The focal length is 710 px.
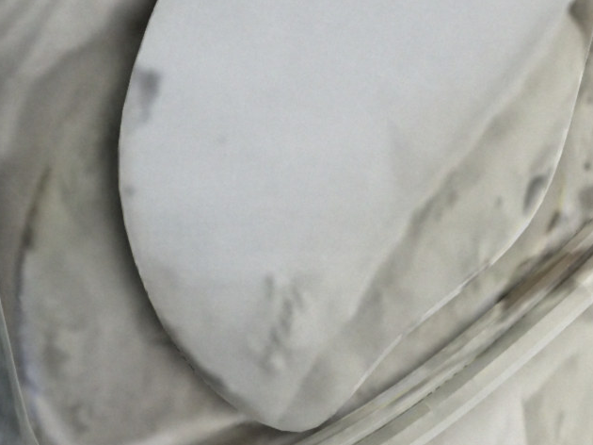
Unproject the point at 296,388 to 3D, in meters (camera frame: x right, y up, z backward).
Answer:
(0.000, -0.050, -0.210)

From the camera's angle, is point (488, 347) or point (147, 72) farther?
point (488, 347)

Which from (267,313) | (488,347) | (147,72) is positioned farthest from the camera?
(488,347)

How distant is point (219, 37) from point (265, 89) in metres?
0.018

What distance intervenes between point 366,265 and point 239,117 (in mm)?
58

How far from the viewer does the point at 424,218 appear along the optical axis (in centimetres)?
21.2

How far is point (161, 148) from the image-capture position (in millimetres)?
189

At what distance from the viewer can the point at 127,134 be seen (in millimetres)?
186

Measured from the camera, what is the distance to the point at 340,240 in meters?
0.208

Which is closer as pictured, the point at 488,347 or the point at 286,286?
the point at 286,286

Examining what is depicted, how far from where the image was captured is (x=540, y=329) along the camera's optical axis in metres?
0.228

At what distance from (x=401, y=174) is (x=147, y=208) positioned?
0.245 ft

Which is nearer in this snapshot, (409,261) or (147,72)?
(147,72)

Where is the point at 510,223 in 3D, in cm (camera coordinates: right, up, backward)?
(6.6, 0.0, -21.8)

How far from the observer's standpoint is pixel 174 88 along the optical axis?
7.37 inches

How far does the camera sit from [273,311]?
0.206 meters

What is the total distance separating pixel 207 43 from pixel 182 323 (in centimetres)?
7.7

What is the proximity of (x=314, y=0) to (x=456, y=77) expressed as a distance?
49 mm

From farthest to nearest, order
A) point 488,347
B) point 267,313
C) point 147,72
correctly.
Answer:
point 488,347 > point 267,313 > point 147,72

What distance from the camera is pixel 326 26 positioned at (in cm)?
19.4

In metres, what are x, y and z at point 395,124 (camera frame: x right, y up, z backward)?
(0.029, 0.028, -0.205)

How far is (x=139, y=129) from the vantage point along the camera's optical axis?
187 millimetres

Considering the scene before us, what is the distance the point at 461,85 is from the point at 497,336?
82 millimetres
